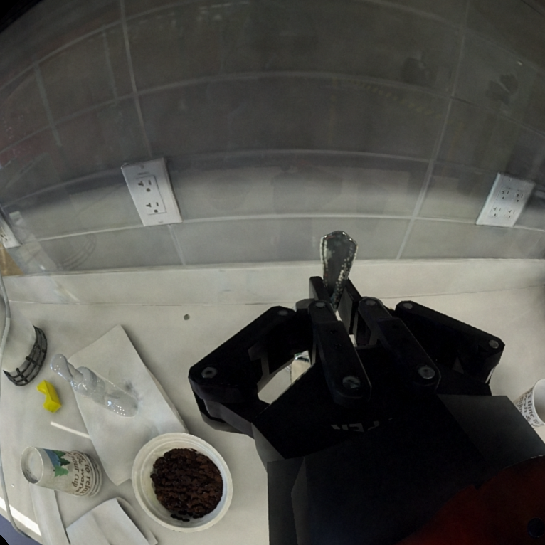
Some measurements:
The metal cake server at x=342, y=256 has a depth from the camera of 13.5 centimetres.
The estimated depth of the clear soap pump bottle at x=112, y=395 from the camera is 34.0 centimetres.
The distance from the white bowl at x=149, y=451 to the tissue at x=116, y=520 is 16.9 centimetres.
